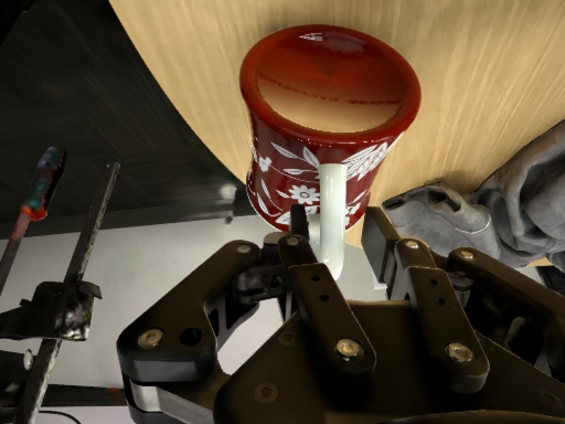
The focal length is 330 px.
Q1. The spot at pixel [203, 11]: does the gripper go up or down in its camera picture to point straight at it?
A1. up

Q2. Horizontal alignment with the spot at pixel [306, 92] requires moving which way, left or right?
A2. left

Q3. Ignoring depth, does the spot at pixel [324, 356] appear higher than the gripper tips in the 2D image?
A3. no

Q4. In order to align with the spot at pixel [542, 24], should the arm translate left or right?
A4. right

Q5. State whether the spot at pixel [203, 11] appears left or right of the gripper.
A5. left

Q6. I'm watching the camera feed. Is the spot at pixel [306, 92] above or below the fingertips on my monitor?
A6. above

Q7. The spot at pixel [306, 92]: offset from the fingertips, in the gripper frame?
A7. left by 1.5 cm / up by 6.3 cm / forward by 1.6 cm

